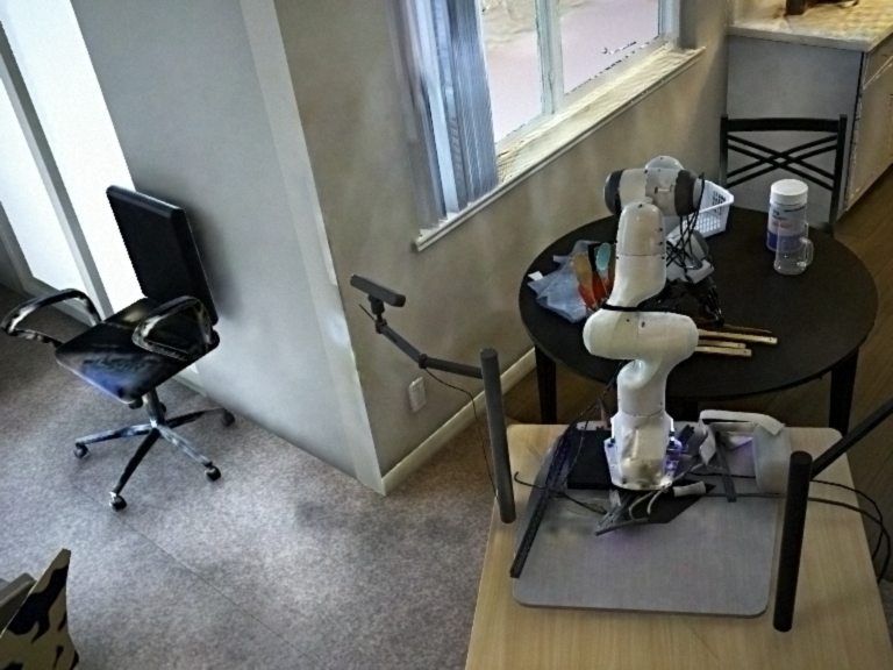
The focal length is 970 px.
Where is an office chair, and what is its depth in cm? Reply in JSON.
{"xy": [179, 292], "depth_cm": 351.1}
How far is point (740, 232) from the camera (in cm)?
320.6
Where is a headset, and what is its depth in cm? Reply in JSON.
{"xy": [776, 435], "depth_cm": 228.0}
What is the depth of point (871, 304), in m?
2.795
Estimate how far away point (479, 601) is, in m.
2.134
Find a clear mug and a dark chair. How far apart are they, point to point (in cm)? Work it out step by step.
Clear mug: at (788, 243), depth ≈ 291.1 cm
Dark chair: at (815, 127), depth ≈ 356.8 cm
Gap in the image plane ≈ 59.1 cm
Depth gap = 356.8 − 291.1 = 65.7 cm
Total distance = √(gap in the image plane² + depth gap²) = √(59.1² + 65.7²) = 88.4 cm
